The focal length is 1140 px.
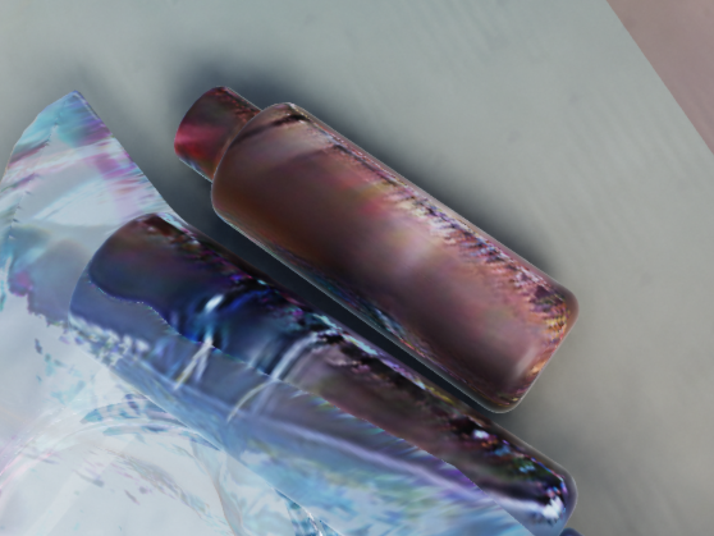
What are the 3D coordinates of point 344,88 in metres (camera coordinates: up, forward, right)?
(0.081, 0.518, -0.006)

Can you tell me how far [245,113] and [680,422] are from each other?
224mm

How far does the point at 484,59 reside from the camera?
508 mm

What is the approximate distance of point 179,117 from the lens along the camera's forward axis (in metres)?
0.531

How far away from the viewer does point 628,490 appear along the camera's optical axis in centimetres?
48.0

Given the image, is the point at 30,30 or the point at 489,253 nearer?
the point at 489,253

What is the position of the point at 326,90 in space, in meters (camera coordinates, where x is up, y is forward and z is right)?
(0.081, 0.520, -0.014)

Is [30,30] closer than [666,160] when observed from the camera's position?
No

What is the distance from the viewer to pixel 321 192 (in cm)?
45.4

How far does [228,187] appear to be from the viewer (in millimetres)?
466

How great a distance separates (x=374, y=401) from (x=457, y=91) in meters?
0.162

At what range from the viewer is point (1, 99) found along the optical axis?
0.549 m

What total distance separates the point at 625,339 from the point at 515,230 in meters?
0.066

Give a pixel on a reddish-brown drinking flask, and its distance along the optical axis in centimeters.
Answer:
[374,260], 44.8 centimeters

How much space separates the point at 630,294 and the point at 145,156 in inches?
9.02

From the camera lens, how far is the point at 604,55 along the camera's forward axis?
1.634 ft

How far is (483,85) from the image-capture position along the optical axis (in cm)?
50.7
